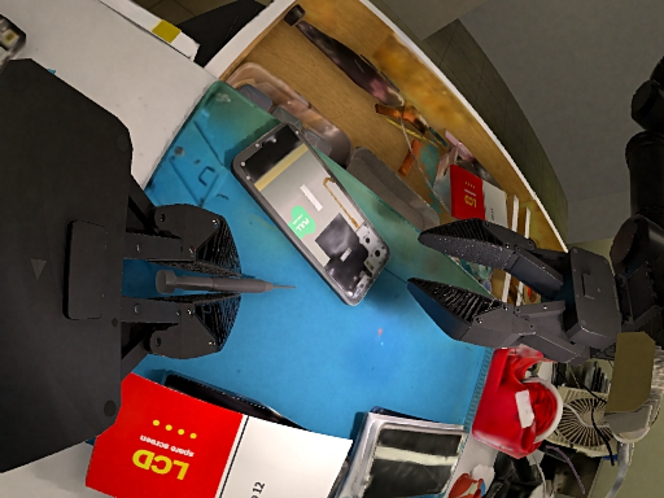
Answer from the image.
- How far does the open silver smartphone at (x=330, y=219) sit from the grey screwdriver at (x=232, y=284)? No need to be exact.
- About 11 centimetres.
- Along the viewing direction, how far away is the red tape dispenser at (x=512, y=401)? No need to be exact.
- About 35 centimetres.
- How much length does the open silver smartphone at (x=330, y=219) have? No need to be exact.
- About 15 centimetres.
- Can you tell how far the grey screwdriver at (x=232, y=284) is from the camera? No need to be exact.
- About 19 centimetres.
